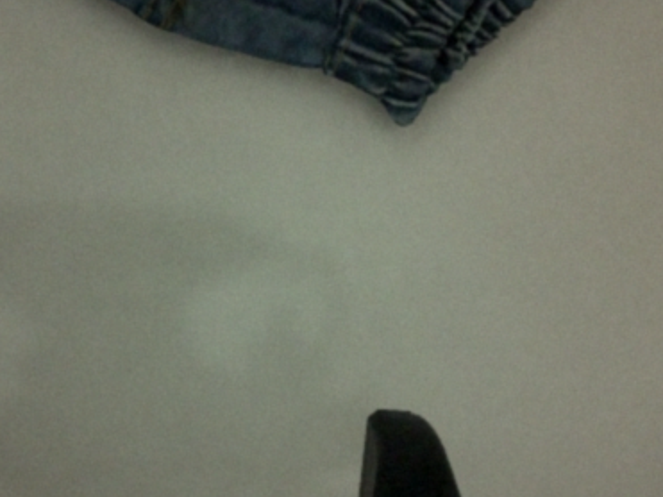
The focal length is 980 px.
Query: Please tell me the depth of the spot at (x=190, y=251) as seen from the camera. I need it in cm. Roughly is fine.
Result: roughly 35 cm
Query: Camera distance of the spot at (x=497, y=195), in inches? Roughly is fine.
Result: roughly 15 in
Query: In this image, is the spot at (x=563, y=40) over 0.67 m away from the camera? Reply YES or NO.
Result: NO
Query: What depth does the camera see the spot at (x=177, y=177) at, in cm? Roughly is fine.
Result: roughly 34 cm
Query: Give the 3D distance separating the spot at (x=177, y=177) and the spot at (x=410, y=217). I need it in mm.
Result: roughly 91 mm
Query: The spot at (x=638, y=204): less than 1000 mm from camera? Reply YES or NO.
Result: YES
